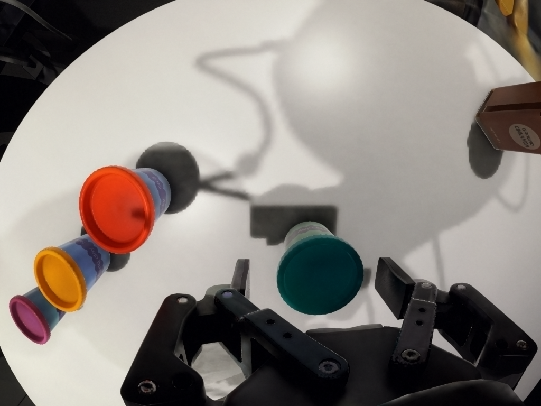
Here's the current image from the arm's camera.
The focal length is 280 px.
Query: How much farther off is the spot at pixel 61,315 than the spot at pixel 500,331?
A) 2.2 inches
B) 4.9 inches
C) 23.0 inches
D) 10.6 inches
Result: B
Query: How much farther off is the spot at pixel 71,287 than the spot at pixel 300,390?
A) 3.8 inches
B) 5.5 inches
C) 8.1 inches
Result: A
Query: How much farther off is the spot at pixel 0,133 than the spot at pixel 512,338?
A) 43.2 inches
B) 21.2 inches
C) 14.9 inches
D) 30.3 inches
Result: D
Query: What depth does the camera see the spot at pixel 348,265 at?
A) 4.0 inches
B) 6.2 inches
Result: B
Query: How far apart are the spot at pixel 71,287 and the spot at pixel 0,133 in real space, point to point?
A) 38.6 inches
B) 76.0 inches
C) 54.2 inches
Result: C
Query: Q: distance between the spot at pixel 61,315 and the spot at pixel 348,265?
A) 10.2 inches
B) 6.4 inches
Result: A
